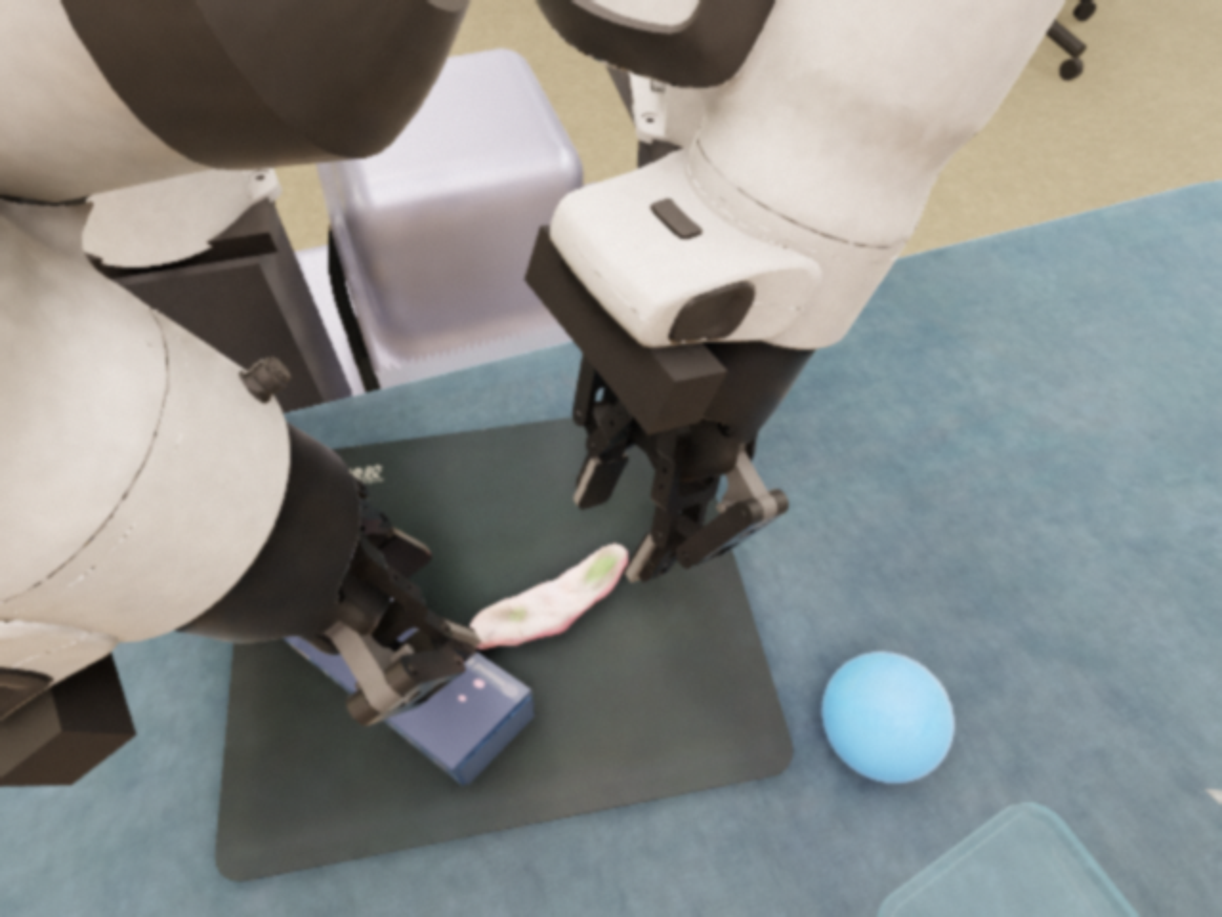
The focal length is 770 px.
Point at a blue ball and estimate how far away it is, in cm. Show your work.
Location: (913, 736)
Edges: (844, 761), (931, 673)
Apparent size = sqrt((931 - 844)**2 + (761 - 673)**2) = 124 px
True size ~ 6.1 cm
Depth = focal length * true size / apparent size = 770 * 6.1 / 124 = 37.9 cm
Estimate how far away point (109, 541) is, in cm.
17.4
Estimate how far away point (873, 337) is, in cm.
57.8
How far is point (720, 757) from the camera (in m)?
0.405
